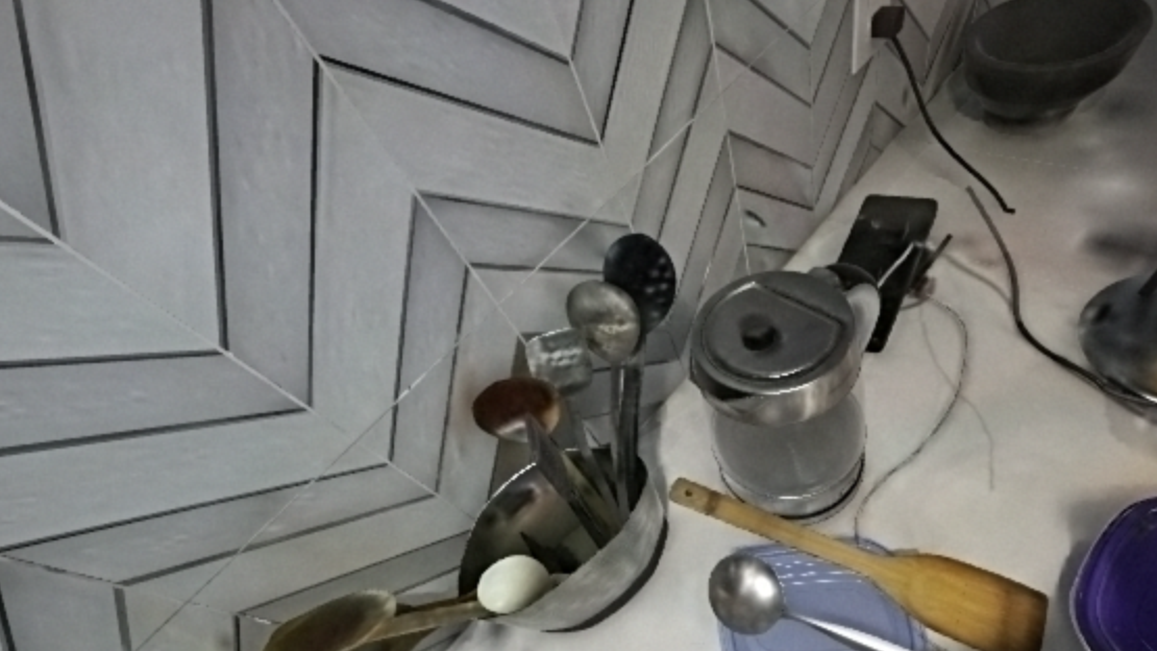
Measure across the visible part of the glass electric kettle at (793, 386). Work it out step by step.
Physical size ~ 14.5 cm
Edge pixels: (688, 375), (864, 395)
Apparent size = sqrt((864 - 688)**2 + (395 - 375)**2) = 177 px
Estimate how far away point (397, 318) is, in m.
0.372
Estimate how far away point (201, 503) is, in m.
0.335
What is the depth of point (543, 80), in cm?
37.0
